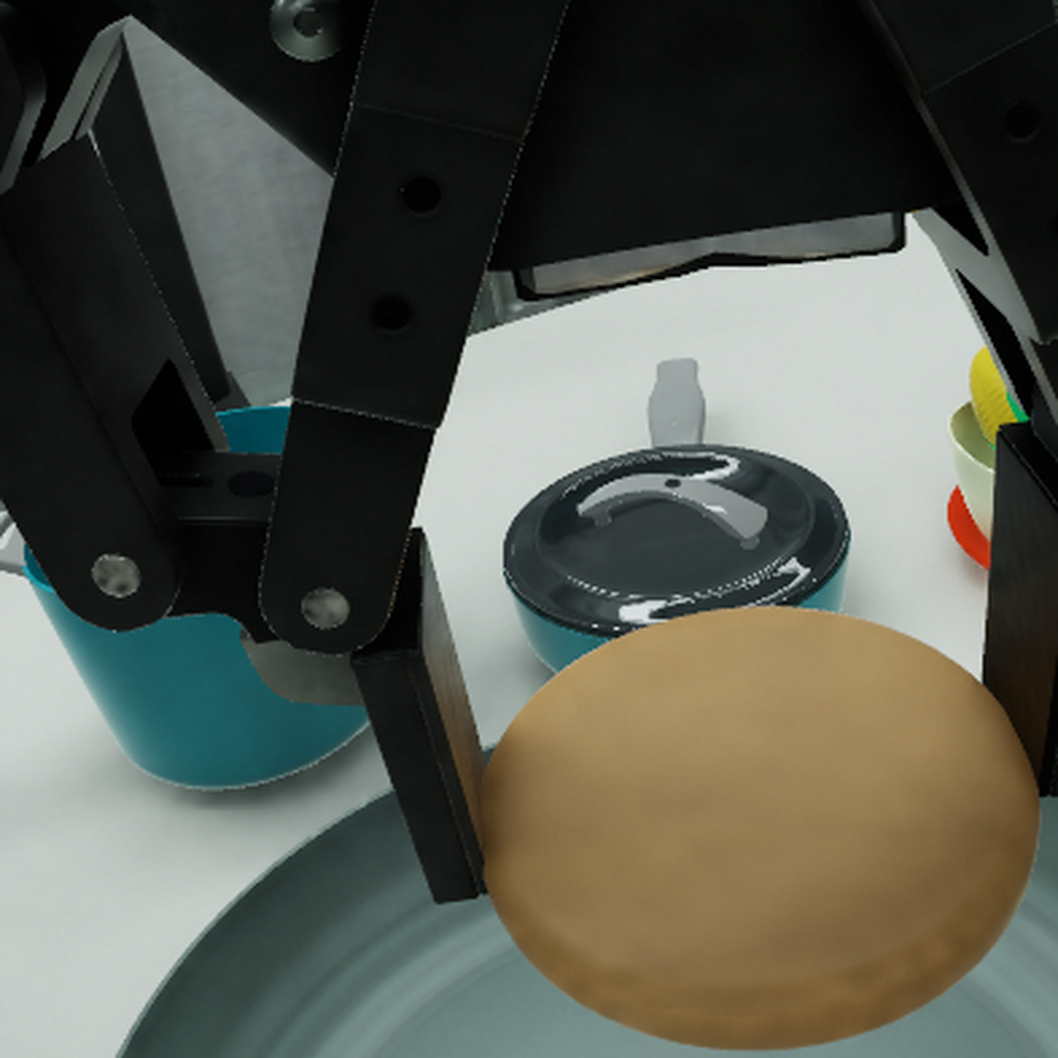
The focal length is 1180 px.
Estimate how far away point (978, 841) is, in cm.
11.8
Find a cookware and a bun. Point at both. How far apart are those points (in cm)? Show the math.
Cookware: pixel (674, 504), depth ~ 39.3 cm
Bun: pixel (717, 911), depth ~ 11.7 cm
Gap in the image plane ~ 8.5 cm
Depth gap = 39.3 - 11.7 = 27.6 cm
Distance = sqrt(gap in the image plane**2 + depth gap**2) = sqrt(8.5**2 + 27.6**2) = 28.9 cm
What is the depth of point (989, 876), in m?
0.115
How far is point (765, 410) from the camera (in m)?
0.506
